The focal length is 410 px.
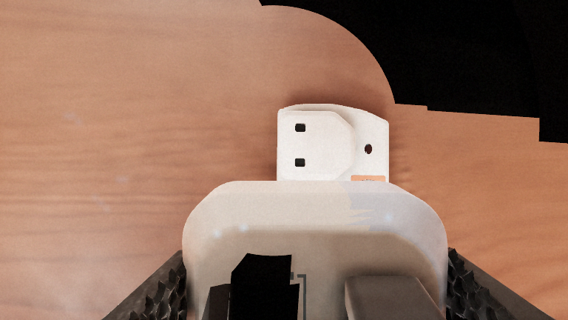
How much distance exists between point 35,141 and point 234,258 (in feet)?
0.74

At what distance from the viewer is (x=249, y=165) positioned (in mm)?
257

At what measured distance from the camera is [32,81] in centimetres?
25.8

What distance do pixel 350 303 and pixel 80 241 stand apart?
0.744 feet

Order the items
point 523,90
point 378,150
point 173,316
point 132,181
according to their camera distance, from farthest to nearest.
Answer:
point 132,181, point 378,150, point 173,316, point 523,90

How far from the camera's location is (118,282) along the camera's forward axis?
0.25 meters

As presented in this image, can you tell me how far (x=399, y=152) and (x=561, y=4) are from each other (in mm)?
252

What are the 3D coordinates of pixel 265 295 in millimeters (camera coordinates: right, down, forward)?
(-1, 6, 17)

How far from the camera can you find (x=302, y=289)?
0.09 m

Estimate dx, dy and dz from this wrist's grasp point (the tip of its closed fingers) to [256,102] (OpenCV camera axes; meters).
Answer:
(-0.025, -0.068, 0.150)

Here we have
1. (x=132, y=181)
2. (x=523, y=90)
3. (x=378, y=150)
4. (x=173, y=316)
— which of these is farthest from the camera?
(x=132, y=181)

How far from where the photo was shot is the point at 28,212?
0.833 ft

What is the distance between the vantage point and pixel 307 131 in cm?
22.1

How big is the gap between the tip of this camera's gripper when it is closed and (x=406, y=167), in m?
0.17

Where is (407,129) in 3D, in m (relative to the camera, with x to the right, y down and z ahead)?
(0.079, -0.020, 0.259)

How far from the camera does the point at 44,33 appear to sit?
0.26 metres

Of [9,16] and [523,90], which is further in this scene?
[9,16]

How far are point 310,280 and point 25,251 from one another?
23.7 cm

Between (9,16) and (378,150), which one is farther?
(9,16)

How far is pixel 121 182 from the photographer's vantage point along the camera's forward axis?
25.6 cm

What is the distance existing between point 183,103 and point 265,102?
0.170 ft

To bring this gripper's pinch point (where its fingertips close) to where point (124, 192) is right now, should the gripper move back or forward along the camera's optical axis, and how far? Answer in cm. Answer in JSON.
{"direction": "forward", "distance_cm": 14.6}

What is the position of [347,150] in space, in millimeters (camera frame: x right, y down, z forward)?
(35, -5, 220)

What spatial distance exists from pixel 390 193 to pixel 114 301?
0.22 m

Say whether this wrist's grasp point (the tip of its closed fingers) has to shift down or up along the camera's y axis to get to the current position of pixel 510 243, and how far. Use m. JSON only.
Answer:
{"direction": "down", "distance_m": 0.022}

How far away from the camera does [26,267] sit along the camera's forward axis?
0.828 feet

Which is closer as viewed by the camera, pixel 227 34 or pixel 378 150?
pixel 378 150
